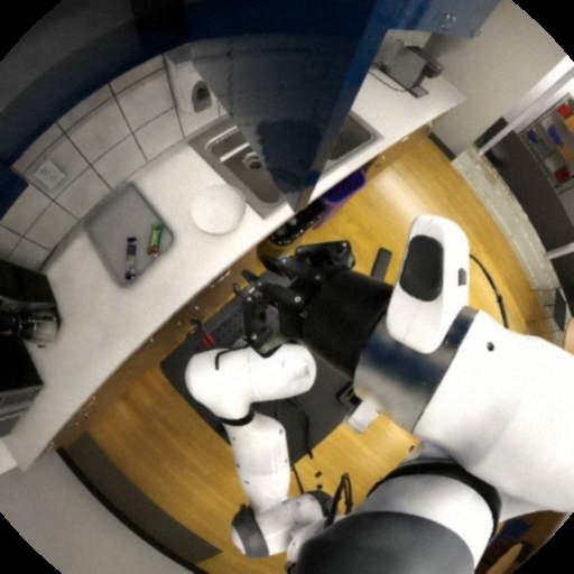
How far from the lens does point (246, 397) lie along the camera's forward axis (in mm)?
413

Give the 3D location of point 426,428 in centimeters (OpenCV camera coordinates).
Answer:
(7.1, 7.2, 10.0)

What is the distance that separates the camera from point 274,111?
22.1 cm

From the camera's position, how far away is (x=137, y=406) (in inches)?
57.21

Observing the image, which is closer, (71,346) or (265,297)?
(265,297)

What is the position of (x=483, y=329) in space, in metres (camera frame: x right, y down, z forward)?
(0.099, 0.021, 0.098)

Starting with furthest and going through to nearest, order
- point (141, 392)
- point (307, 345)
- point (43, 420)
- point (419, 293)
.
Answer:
1. point (141, 392)
2. point (43, 420)
3. point (307, 345)
4. point (419, 293)

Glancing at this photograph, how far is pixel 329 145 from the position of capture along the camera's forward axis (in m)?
0.20

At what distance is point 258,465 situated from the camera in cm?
37.7

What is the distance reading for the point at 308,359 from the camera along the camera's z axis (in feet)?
1.47

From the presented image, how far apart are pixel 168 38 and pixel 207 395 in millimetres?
712

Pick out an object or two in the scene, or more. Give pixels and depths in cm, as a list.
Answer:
- green wrapped snack bar (156,227): 83.4 cm
- grey tray (121,204): 85.5 cm

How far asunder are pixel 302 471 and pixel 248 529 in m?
1.59

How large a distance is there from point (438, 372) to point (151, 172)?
1.17 metres

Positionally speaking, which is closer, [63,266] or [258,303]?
[258,303]

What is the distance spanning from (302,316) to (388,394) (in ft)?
0.32

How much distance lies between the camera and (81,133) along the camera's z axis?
0.53m

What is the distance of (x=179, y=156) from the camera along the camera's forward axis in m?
0.93
